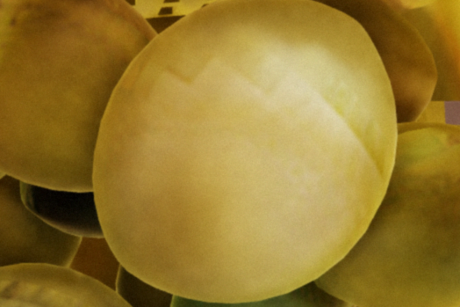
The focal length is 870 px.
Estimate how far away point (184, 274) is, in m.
0.154
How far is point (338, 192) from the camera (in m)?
0.147
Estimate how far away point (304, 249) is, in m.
0.150
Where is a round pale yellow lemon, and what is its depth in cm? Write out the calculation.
Pixel: (284, 155)
Endpoints: (106, 108), (387, 188)
Span in the image = √((387 − 106)² + (188 − 108)²) = 292 px
True span ≈ 5.2 cm
Depth = focal length × true span ÷ span in the image = 870 × 5.2 ÷ 292 = 15.5 cm
